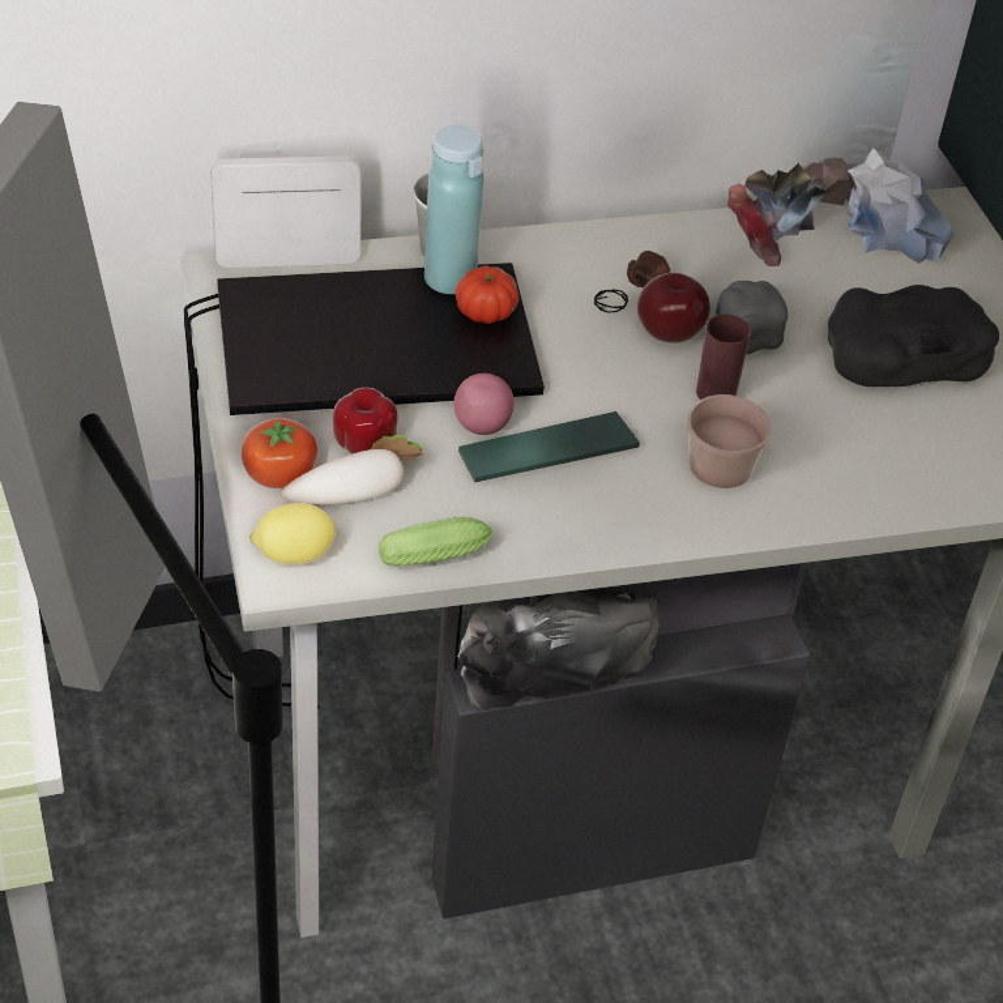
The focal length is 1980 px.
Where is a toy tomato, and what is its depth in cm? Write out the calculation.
Position in the image: (264, 455)
Edge pixels: (247, 472), (309, 430)
Size in pixels = sqrt((309 - 247)**2 + (472 - 430)**2) = 75 px
Real size ~ 8.2 cm
Distance = focal length * real size / size in pixels = 1980 * 8.2 / 75 = 216.5 cm
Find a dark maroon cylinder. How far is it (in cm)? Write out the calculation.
Position in the image: (729, 348)
Edge pixels: (701, 354), (744, 361)
Size in pixels = sqrt((744 - 701)**2 + (361 - 354)**2) = 44 px
Real size ~ 4.9 cm
Distance = focal length * real size / size in pixels = 1980 * 4.9 / 44 = 220.5 cm
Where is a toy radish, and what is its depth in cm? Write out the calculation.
Position in the image: (320, 483)
Edge pixels: (344, 457), (364, 499)
Size in pixels = sqrt((364 - 344)**2 + (499 - 457)**2) = 47 px
Real size ~ 5.1 cm
Distance = focal length * real size / size in pixels = 1980 * 5.1 / 47 = 214.9 cm
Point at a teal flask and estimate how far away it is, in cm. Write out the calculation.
Position in the image: (462, 150)
Edge pixels: (427, 208), (481, 211)
Size in pixels = sqrt((481 - 427)**2 + (211 - 208)**2) = 54 px
Real size ~ 6.5 cm
Distance = focal length * real size / size in pixels = 1980 * 6.5 / 54 = 238.3 cm
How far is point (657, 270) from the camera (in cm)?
245.2
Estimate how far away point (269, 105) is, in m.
2.387
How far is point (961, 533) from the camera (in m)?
2.221
